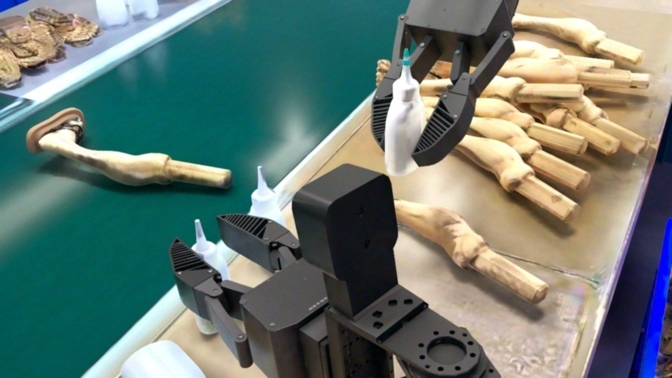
Prompt: Distance, the blue crate located at (651,340) to the tan toy leg located at (476,248)?
Response: 0.48 m.

Prompt: Distance between the spot at (342,52) and the white glue bottle located at (405,122) please
Response: 0.51 m.

Prompt: Which is more close to camera, the blue crate located at (651,340) or the white glue bottle located at (405,122)?
Response: The white glue bottle.

Prompt: I'd like the distance from the camera to the tan toy leg located at (476,248).
Response: 0.59 m.

Prompt: Checking: how far is the spot at (247,154) from the spot at (642,344)?
Response: 0.74 m.

